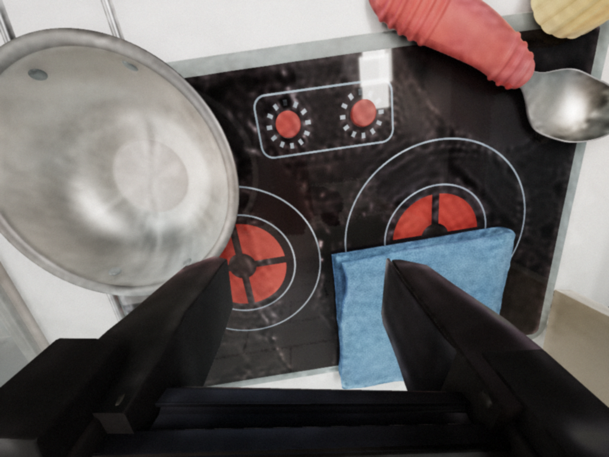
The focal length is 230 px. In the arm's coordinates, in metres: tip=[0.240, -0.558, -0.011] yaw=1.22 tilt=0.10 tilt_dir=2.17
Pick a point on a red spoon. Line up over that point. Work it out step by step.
Red spoon: at (477, 28)
Where the gripper would land: (300, 232)
Offset right in the image ~ 0.072 m
Offset up in the image ~ 0.090 m
Image right, in the arm's axes = (cos(yaw), sin(yaw)) = (cos(1.22), sin(1.22)) = (0.344, 0.939)
Image up, in the arm's axes = (-sin(yaw), cos(yaw)) = (-0.939, 0.344)
Move = offset right * image right + offset up * image up = 0.072 * (0.344, 0.939) + 0.090 * (-0.939, 0.344) = (-0.060, 0.099) m
Goal = tip + move = (0.240, -0.558) + (-0.060, 0.099) = (0.180, -0.459) m
Length of the move = sqrt((-0.060)**2 + 0.099**2) = 0.116 m
Lined up before the move (within 0.02 m)? 0.116 >= 0.02, so no
